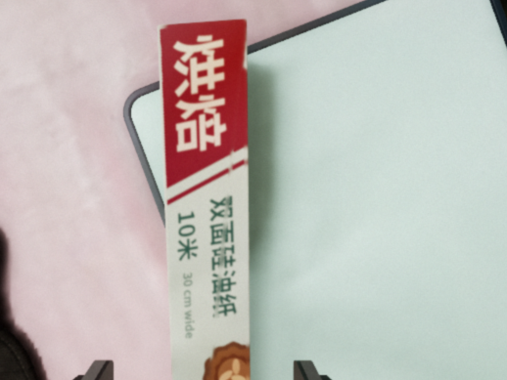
1. Tell me if the tool tip is pointed at the point at [174, 257] with no more than 2 centimetres of miss. Return a boolean.
False
2. Tell me if the tool tip is pointed at the point at [385, 280] with no more than 5 centimetres of miss. Return a boolean.
False
3. How much more forward travel do the fingers need to be level with the point at [174, 257]? No need to be exact.
1 centimetre
